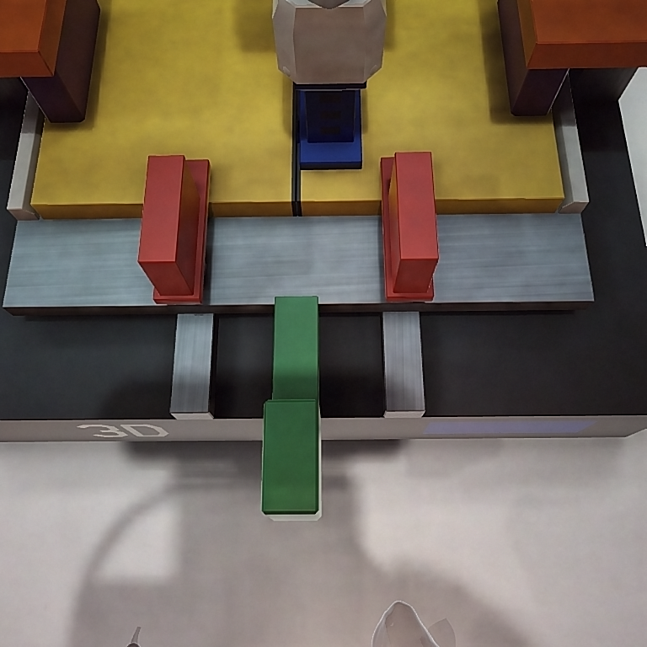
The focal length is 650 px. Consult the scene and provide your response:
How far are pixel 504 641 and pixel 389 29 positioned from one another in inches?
6.87

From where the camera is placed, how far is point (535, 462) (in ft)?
0.650

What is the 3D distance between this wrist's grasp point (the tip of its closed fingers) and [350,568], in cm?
9.3

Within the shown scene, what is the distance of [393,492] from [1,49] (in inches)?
5.97

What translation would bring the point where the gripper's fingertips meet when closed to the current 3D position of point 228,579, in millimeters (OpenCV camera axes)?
(-20, 20, 89)

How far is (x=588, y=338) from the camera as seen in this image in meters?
0.175

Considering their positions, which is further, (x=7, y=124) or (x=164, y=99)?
(x=7, y=124)

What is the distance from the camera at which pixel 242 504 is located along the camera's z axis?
19.5cm

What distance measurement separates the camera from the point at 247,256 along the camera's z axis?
170 millimetres

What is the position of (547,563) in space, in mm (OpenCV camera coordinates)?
(65, 69, 188)

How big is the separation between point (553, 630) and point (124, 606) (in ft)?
0.397

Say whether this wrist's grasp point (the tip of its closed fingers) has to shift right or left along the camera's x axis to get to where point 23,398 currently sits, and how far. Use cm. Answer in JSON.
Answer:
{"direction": "left", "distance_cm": 7.2}

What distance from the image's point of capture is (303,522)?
0.634 ft

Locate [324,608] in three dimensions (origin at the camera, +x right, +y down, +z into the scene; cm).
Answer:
(0.0, 8.1, 18.5)

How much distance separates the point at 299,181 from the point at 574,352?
0.086m

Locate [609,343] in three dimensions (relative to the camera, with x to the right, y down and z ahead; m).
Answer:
(0.076, 0.005, 0.175)

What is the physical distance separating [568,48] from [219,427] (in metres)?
0.126

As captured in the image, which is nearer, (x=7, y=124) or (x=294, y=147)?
(x=294, y=147)

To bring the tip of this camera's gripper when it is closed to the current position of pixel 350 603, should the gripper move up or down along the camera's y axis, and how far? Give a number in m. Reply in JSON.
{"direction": "down", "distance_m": 0.026}

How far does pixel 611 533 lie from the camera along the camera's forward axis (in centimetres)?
19.1

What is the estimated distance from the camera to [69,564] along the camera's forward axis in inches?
7.50

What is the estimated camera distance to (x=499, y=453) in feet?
0.654

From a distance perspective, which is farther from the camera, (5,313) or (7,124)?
(7,124)

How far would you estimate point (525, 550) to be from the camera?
0.622 feet

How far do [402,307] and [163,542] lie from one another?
3.90 inches
